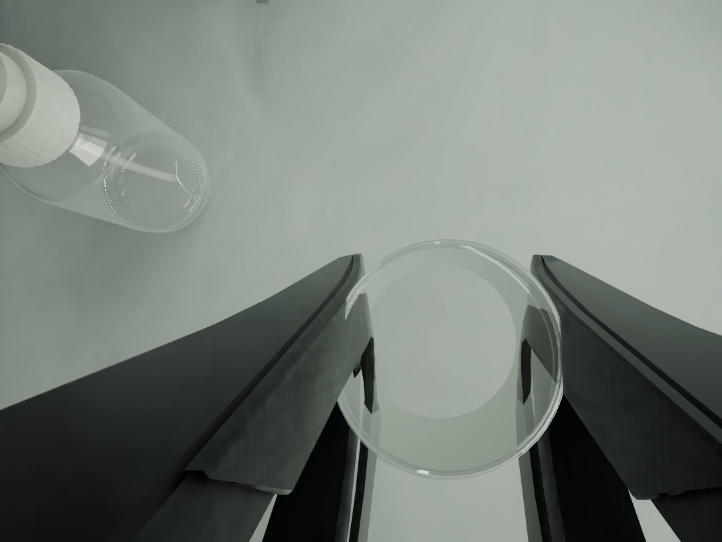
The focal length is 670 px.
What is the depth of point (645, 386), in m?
0.043
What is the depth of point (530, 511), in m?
0.076
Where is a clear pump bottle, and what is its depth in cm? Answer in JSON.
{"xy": [124, 156], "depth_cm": 15.5}
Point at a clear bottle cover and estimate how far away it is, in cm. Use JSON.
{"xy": [471, 396], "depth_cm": 6.4}
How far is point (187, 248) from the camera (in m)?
0.217
